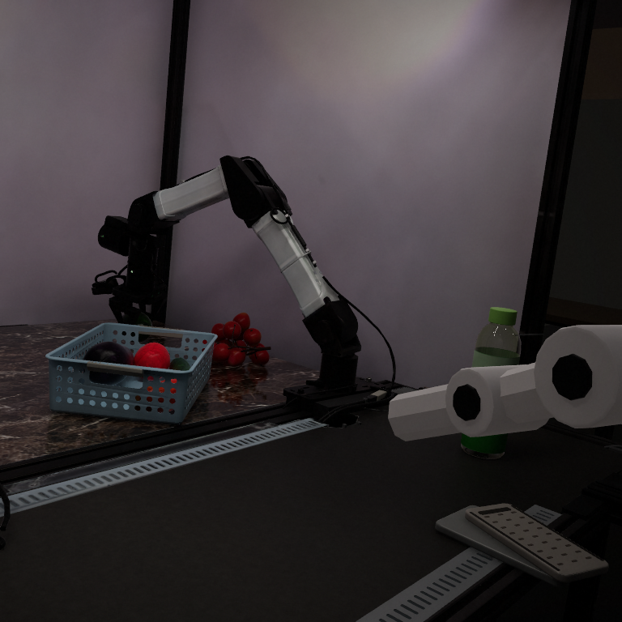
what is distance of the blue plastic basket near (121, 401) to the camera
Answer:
100.8 centimeters.
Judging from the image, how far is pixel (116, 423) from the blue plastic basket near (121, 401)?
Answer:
3.2 centimeters.
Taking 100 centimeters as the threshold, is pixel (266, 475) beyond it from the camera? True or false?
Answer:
False.
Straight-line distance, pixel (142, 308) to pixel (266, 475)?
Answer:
73.0 centimeters.
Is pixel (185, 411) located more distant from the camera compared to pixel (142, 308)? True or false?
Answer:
False.
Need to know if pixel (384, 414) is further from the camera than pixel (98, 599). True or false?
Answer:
True.
